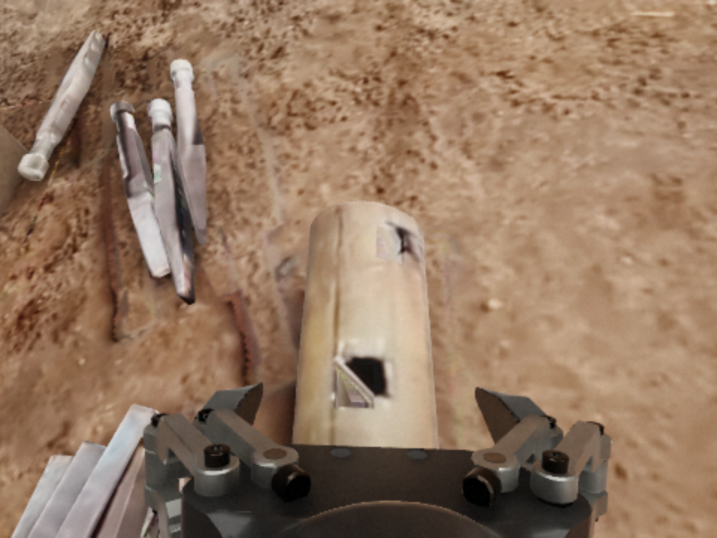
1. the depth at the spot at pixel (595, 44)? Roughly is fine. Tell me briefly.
Somewhere near 0.37 metres.
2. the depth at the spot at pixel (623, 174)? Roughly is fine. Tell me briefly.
Somewhere near 0.31 metres.
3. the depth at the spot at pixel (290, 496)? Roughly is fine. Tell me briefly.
Somewhere near 0.11 metres.
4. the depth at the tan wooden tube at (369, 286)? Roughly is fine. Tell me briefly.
Somewhere near 0.23 metres.
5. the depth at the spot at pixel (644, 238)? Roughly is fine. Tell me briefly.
Somewhere near 0.28 metres.
